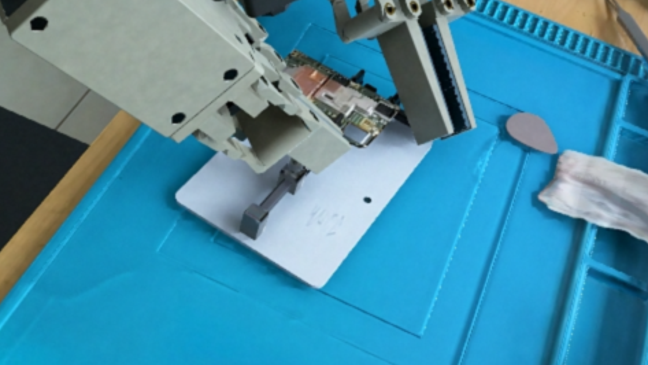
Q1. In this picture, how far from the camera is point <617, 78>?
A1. Roughly 57.1 centimeters from the viewpoint.

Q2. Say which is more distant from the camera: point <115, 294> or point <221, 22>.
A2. Point <115, 294>, it's more distant.

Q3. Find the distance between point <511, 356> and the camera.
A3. Around 41.9 centimeters.

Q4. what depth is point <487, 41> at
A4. It's about 57.0 centimeters away.

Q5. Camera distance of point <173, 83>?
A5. 30.0 centimeters.

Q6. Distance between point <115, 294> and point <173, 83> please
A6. approx 12.7 centimeters

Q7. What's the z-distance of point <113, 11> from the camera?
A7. Somewhere near 26.7 centimeters.

